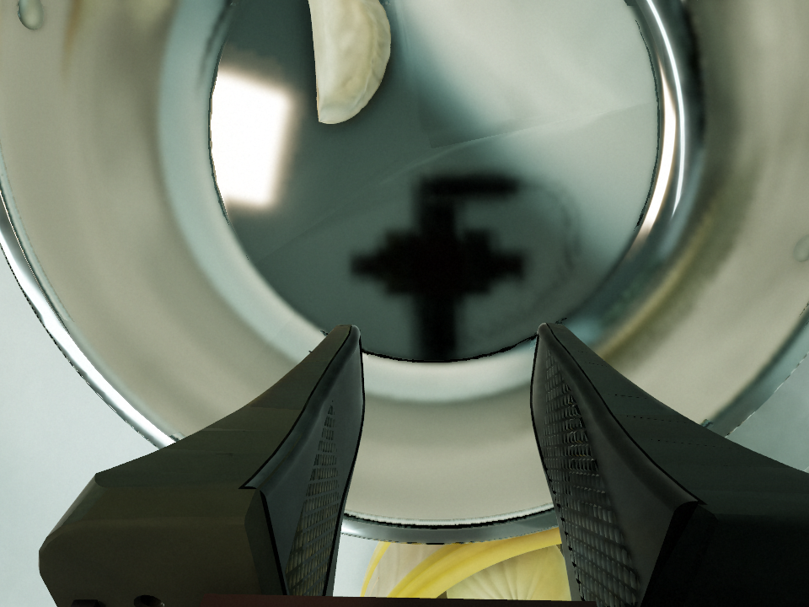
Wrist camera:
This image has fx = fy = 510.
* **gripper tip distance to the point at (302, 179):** 13.3 cm
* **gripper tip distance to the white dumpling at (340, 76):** 12.5 cm
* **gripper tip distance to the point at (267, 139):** 14.6 cm
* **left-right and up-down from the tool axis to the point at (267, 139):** left 7.5 cm and up 2.8 cm
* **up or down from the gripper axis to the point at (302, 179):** up
